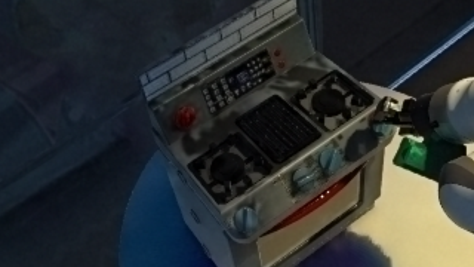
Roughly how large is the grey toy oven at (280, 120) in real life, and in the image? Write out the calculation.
Physical span ≈ 42.7 cm
Opposite edges: (176, 197), (347, 72)
Apparent span = sqrt((347 - 176)^2 + (197 - 72)^2) = 212 px
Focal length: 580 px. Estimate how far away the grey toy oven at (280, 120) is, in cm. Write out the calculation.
Depth = focal length * physical span / apparent span = 580 * 42.7 / 212 = 116.8 cm
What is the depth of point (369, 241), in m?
1.25
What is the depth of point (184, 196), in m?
1.18
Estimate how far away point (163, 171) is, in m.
1.49
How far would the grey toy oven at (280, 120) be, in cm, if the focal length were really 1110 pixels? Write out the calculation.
Depth = focal length * physical span / apparent span = 1110 * 42.7 / 212 = 223.6 cm
